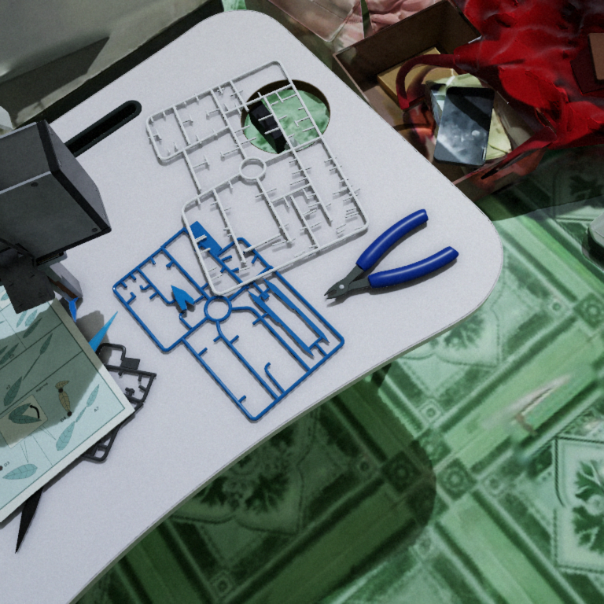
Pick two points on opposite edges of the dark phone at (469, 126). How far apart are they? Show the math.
True size ≈ 6.7 cm
Opposite edges: (440, 122), (489, 129)
Size in pixels = sqrt((489 - 440)^2 + (129 - 122)^2) = 49 px
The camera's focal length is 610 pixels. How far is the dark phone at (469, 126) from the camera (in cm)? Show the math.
Distance from the camera = focal length * true size / size in pixels = 610 * 6.7 / 49 = 83.4 cm
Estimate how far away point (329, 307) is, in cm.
51.7
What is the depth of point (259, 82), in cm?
61.4
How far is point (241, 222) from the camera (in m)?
0.56
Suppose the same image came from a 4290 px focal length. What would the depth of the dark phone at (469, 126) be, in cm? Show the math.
Distance from the camera = focal length * true size / size in pixels = 4290 * 6.7 / 49 = 586.6 cm
